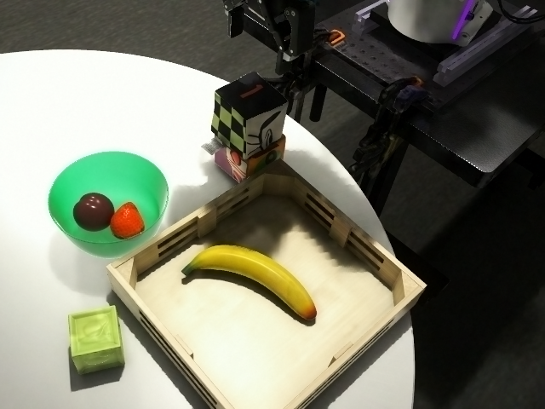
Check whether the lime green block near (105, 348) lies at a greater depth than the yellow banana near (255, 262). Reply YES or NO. NO
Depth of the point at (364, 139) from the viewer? 1019 mm or so.
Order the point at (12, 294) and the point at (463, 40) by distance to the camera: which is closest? The point at (12, 294) is closer.
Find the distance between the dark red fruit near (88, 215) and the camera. The dark red fruit near (88, 215) sits about 745 mm away.
